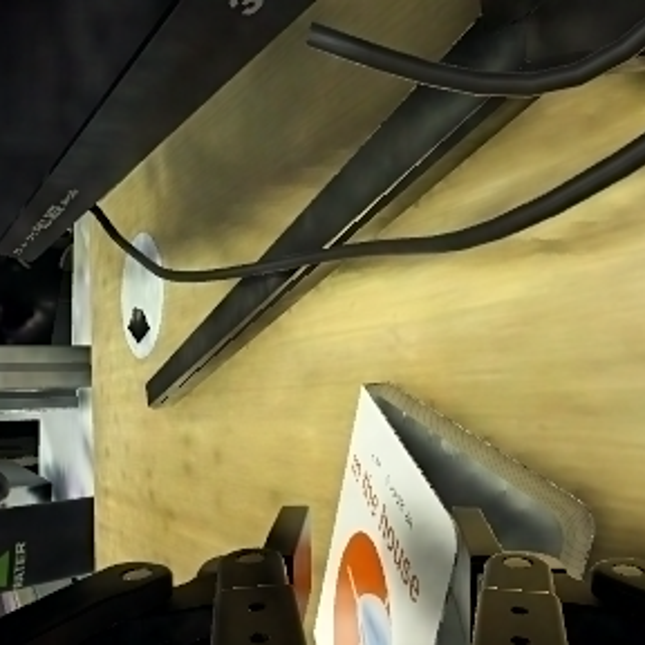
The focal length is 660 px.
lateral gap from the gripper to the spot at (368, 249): 0.003 meters left.
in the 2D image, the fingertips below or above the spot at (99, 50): Below.
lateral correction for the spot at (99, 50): Left.
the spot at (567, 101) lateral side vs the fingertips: Right.
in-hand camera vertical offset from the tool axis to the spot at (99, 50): 0.134 meters up.
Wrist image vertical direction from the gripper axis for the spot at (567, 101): Up.
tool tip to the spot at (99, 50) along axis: 0.020 meters.
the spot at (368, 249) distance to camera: 0.218 meters.
